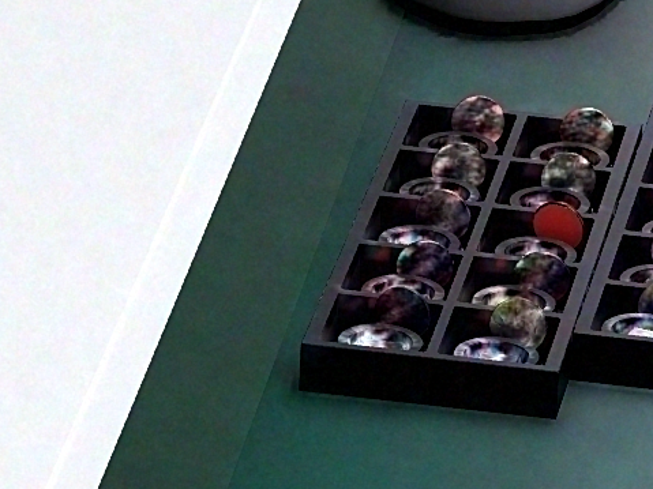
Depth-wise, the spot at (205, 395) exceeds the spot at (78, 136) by 1.86m.
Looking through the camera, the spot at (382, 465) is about 3.28m away.
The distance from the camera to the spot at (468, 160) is 3.59m.
